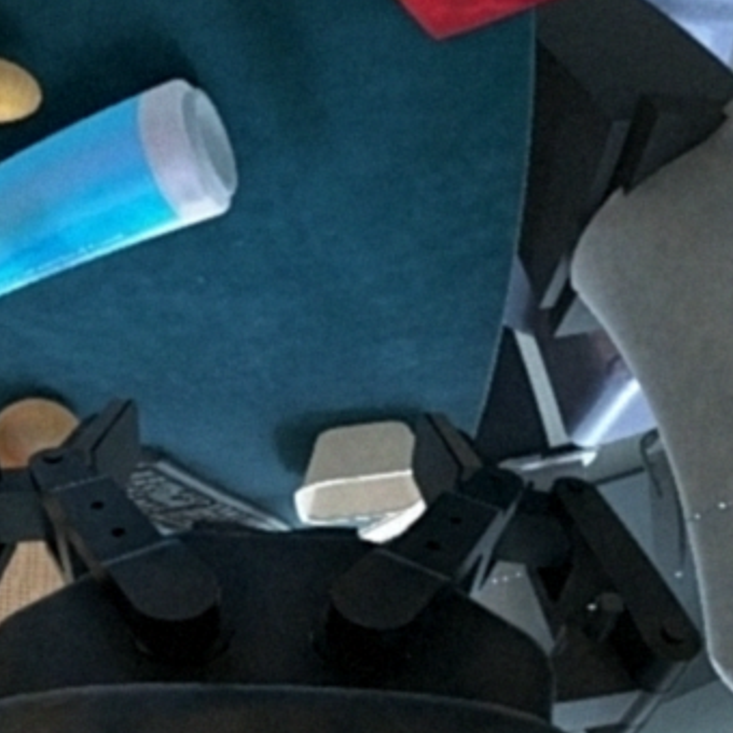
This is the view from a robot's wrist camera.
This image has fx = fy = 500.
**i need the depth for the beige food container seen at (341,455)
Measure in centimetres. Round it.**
I'd say 39 centimetres.

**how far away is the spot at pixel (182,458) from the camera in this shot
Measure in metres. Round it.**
Looks like 0.43 metres.

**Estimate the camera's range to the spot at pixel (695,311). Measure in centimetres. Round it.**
Maybe 18 centimetres.

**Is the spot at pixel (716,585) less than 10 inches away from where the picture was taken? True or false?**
true

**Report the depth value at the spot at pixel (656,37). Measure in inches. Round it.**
9 inches or so.

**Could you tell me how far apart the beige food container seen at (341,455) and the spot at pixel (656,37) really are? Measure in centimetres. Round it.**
Just about 37 centimetres.

